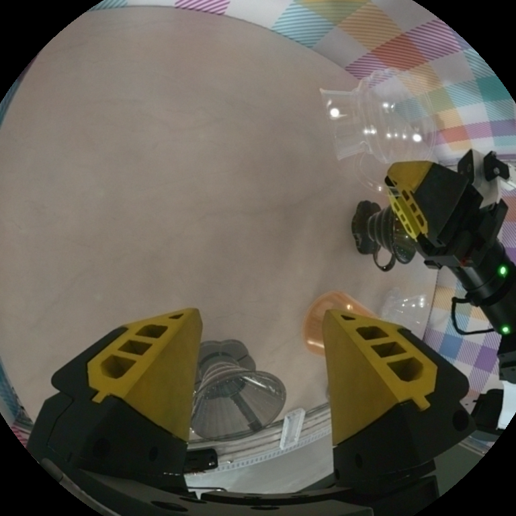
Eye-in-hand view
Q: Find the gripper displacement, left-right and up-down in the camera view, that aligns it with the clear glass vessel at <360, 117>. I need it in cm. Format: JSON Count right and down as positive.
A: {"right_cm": 8, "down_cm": -11}
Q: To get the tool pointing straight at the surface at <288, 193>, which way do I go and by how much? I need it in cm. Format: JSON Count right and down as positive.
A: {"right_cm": 3, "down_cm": -1}
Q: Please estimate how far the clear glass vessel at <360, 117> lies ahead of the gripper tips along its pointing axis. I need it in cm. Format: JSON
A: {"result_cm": 11}
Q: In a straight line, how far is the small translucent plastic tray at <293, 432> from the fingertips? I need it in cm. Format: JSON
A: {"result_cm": 39}
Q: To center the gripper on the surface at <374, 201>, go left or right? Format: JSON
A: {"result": "right"}
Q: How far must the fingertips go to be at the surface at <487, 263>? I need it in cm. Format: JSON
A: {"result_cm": 18}
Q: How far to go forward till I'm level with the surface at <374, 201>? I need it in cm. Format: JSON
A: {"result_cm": 28}
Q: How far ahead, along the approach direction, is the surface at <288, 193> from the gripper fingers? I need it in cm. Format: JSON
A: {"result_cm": 19}
